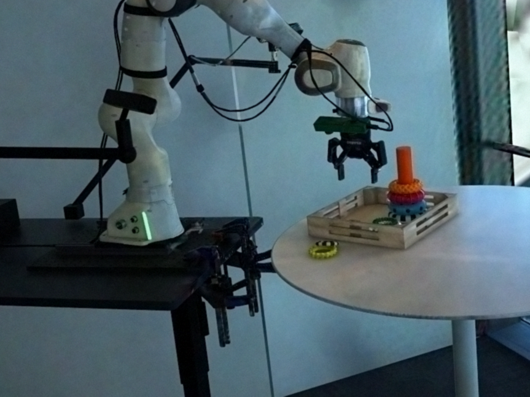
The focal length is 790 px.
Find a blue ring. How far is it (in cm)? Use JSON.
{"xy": [392, 207], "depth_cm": 205.6}
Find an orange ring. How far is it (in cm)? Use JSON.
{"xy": [404, 188], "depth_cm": 202.5}
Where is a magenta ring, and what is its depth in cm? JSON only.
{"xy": [418, 194], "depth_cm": 203.5}
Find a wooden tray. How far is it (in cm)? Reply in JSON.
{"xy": [370, 206], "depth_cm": 223.1}
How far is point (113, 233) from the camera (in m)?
2.10
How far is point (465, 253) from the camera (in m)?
1.81
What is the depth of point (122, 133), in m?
1.51
